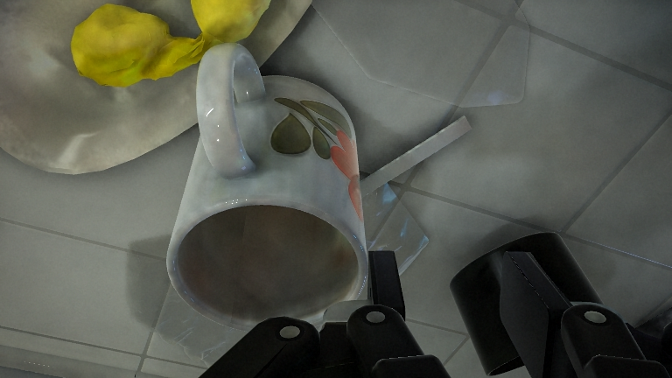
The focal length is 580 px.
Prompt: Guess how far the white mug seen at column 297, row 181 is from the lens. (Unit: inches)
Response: About 8.9 inches

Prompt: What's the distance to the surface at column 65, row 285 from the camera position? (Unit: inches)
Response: About 15.3 inches

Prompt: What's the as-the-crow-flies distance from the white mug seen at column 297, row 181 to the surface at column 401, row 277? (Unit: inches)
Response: About 7.4 inches

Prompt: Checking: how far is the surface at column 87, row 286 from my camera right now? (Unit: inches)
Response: About 15.4 inches

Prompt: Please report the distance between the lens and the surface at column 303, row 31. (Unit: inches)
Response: About 11.0 inches

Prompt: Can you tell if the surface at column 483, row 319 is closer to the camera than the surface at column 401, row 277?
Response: Yep

